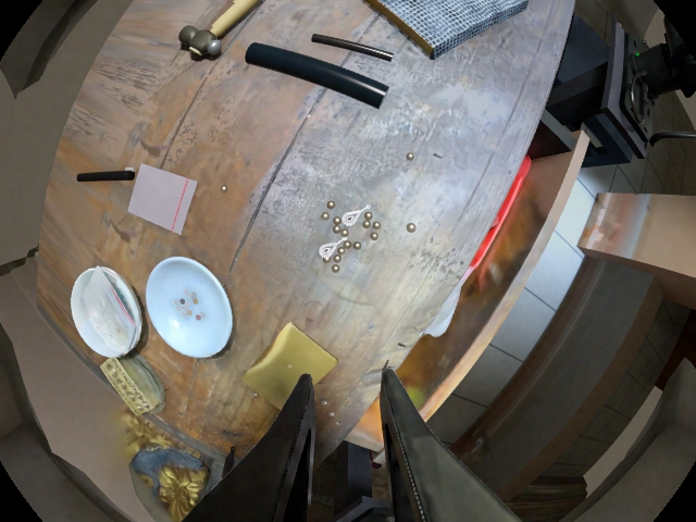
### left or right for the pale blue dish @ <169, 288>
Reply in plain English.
Aligning the TCP with the pale blue dish @ <169, 288> requires a shift to the left.

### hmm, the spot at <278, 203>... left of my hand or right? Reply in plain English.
With respect to the fingers, the spot at <278, 203> is located on the left.

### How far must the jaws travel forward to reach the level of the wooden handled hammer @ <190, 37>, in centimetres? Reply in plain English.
The along-axis distance from the fingertips to the wooden handled hammer @ <190, 37> works out to 18 centimetres.

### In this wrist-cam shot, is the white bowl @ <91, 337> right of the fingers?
No

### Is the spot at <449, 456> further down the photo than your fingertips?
Yes.

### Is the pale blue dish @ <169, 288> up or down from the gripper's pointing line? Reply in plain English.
In gripper coordinates, the vertical direction toward the pale blue dish @ <169, 288> is down.

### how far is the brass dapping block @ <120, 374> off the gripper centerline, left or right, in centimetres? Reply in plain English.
To line the gripper up with the brass dapping block @ <120, 374>, it needs to move 27 centimetres to the left.

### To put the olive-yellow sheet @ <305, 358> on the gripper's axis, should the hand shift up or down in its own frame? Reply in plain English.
For pointing at the olive-yellow sheet @ <305, 358>, the required vertical shift in the tool frame is down.

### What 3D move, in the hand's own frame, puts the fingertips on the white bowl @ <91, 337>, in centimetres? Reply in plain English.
In the gripper frame, the offset from the fingertips to the white bowl @ <91, 337> is 28 centimetres to the left, 8 centimetres down and 7 centimetres forward.

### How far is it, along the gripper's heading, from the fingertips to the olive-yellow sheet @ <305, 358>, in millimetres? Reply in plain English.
The forward offset of the olive-yellow sheet @ <305, 358> from the gripper's fingertips along the approach axis is 99 millimetres.

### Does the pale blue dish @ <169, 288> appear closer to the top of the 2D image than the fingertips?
Yes.

